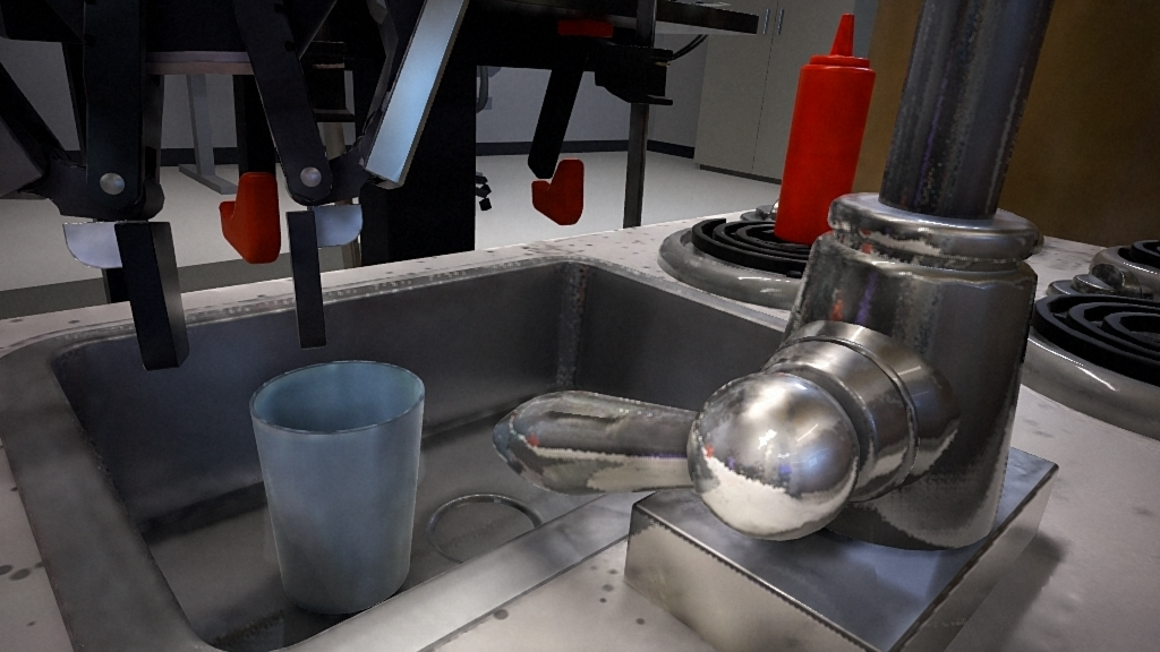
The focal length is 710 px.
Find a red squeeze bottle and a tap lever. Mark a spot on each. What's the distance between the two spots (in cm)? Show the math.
Red squeeze bottle: at (822, 137), depth ≈ 33.4 cm
Tap lever: at (777, 470), depth ≈ 9.6 cm
Offset in the image plane ≈ 13.8 cm
Depth offset = 33.4 − 9.6 = 23.8 cm
Distance = √(offset in the image plane² + depth offset²) = √(13.8² + 23.8²) = 27.5 cm
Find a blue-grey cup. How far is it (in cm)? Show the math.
Position in the image: (326, 556)
Opposite edges: (267, 500), (417, 472)
Size in the image = √((417 − 267)² + (500 − 472)²) = 153 px
True size ≈ 4.2 cm
Depth = focal length × true size ÷ size in the image = 710 × 4.2 ÷ 153 = 19.5 cm
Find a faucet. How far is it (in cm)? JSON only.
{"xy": [935, 177], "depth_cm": 11.8}
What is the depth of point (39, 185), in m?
0.159
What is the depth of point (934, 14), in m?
0.114
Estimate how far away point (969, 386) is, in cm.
11.8
